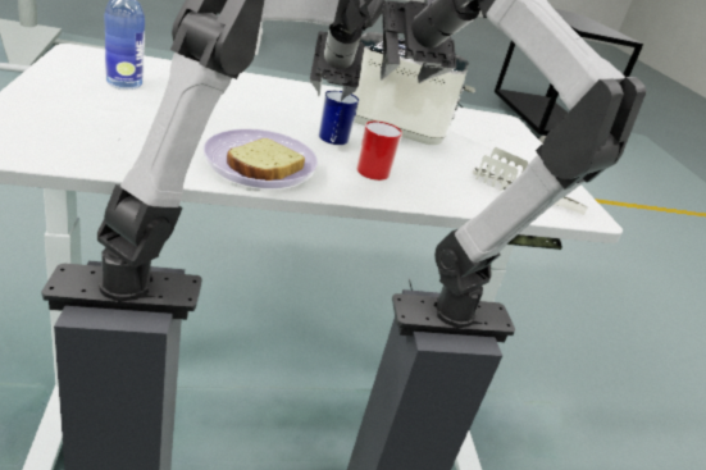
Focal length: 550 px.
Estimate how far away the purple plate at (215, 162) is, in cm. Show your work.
True size: about 20.1 cm
Edge pixels: (205, 159), (317, 159)
Size in the image = 317 - 205 = 112 px
Depth = focal length * true size / size in the image = 550 * 20.1 / 112 = 98.7 cm
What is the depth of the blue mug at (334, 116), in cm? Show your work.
True size: about 6.7 cm
Edge pixels: (321, 114), (353, 121)
Size in the image = sqrt((353 - 321)^2 + (121 - 114)^2) = 33 px
Depth = focal length * true size / size in the image = 550 * 6.7 / 33 = 111.7 cm
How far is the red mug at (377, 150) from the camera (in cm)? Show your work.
True size: about 11.6 cm
Edge pixels: (371, 179), (385, 121)
Size in the image = sqrt((385 - 371)^2 + (179 - 121)^2) = 60 px
Depth = focal length * true size / size in the image = 550 * 11.6 / 60 = 106.3 cm
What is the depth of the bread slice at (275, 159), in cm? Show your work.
True size: about 13.4 cm
Edge pixels: (227, 159), (304, 159)
Size in the image = 304 - 227 = 77 px
Depth = focal length * true size / size in the image = 550 * 13.4 / 77 = 95.7 cm
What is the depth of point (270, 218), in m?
2.275
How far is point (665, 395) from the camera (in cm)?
188.8
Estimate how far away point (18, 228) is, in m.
1.875
